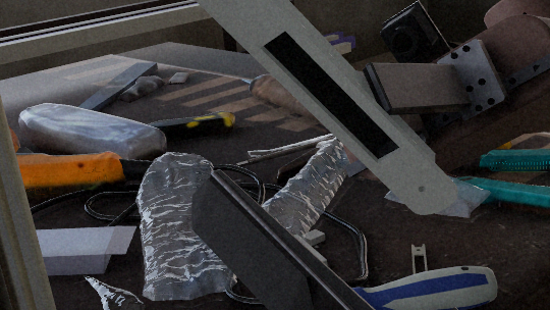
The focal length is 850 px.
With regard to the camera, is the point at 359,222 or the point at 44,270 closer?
the point at 44,270

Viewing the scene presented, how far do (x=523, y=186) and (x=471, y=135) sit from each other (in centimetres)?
36.3

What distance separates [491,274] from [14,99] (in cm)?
98.9

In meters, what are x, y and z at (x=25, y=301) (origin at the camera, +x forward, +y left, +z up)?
(0.349, 0.099, -0.058)

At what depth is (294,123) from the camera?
3.791 ft

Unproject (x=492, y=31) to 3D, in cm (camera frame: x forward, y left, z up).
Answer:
(46.7, -12.1, 6.9)

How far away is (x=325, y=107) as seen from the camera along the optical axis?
399mm

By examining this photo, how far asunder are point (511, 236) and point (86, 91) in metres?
0.866

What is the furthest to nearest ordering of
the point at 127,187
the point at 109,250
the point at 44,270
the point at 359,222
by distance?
1. the point at 127,187
2. the point at 359,222
3. the point at 109,250
4. the point at 44,270

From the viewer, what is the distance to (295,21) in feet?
1.209

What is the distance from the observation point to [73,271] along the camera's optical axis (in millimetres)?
770

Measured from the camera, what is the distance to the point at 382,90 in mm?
398

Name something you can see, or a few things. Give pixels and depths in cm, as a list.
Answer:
- white cardboard box (67, 260): 76.5 cm
- black cord (110, 193): 93.1 cm
- small plastic scrap (124, 302): 69.6 cm
- white window lock (343, 100): 40.5 cm

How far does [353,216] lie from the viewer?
0.838 metres

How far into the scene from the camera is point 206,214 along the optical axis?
0.286m

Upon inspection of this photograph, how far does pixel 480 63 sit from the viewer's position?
458 mm

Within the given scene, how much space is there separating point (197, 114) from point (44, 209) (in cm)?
35.4
